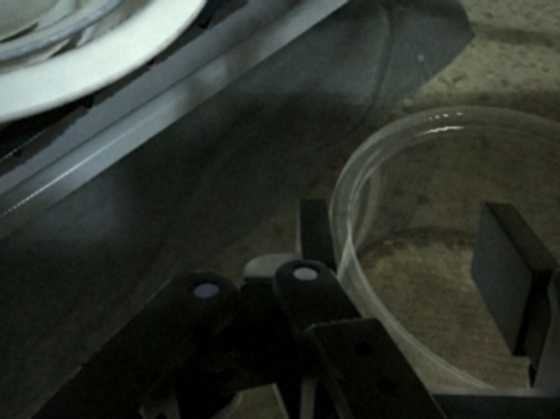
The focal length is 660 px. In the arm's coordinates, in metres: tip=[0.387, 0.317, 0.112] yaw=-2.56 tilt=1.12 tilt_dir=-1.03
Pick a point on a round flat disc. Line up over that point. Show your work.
Round flat disc: pixel (444, 285)
Spot straight below the gripper: (319, 412)
Gap right in the picture: about 0.058 m
Gap up in the picture: about 0.062 m
Picture right, in the arm's axes = (cos(yaw), sin(yaw)) = (cos(-2.56), sin(-2.56)) = (-0.836, -0.549)
Picture up, in the arm's axes = (-sin(yaw), cos(yaw)) = (0.549, -0.836)
Move = gap right * picture right + gap up * picture up = 0.058 * (-0.836, -0.549) + 0.062 * (0.549, -0.836) = (-0.014, -0.084) m
Target = tip + move = (0.387, 0.317) + (-0.014, -0.084) = (0.373, 0.233) m
Distance to move = sqrt((-0.014)^2 + (-0.084)^2) = 0.085 m
Already lined up (within 0.02 m)? 0.085 >= 0.02, so no
